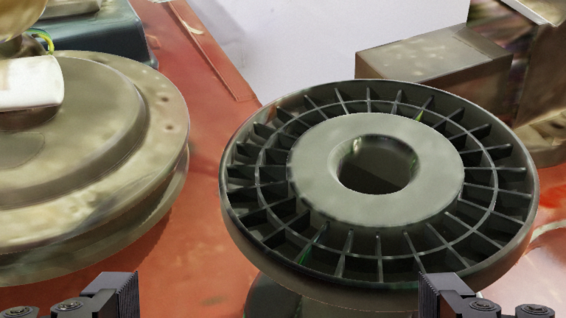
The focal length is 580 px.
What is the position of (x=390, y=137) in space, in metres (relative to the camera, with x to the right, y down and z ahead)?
(0.051, -0.010, 0.276)

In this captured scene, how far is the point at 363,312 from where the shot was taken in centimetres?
28.5

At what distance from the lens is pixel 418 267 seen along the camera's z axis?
8.67 inches

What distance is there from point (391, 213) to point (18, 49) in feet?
0.819

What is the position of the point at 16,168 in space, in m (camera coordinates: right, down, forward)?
(-0.153, 0.005, 0.335)

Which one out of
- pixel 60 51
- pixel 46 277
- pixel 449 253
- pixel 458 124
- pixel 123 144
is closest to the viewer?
pixel 449 253

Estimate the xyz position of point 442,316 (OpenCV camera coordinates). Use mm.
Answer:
(36, 35, 130)

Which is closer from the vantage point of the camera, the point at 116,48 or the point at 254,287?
the point at 254,287

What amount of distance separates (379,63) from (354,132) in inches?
5.56

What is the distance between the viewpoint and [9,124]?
358 mm

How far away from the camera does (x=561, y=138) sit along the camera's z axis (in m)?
0.423

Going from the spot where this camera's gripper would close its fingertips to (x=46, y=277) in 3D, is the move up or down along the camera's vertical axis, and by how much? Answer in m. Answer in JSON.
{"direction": "down", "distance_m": 0.032}

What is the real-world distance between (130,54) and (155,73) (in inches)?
4.89

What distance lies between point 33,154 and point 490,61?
302 mm

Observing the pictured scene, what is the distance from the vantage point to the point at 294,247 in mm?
240

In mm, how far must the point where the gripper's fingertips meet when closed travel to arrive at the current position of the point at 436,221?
108

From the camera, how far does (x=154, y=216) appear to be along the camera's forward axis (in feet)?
1.211

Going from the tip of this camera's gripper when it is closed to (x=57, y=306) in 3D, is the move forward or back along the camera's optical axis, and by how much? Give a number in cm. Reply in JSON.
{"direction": "back", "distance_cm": 3.1}

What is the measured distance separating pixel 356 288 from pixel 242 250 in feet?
0.171

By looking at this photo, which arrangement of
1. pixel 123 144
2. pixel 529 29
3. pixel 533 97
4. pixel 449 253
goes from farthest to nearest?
pixel 533 97 → pixel 529 29 → pixel 123 144 → pixel 449 253

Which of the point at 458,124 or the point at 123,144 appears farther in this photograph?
the point at 123,144

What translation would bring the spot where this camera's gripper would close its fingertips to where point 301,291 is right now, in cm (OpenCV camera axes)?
(0.8, 1.4, 6.9)

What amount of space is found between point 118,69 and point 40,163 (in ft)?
0.425

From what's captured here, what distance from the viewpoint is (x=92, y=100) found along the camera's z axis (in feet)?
1.274

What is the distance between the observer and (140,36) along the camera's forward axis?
547 mm

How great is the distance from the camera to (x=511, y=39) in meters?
0.405

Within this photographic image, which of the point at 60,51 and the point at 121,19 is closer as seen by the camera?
the point at 60,51
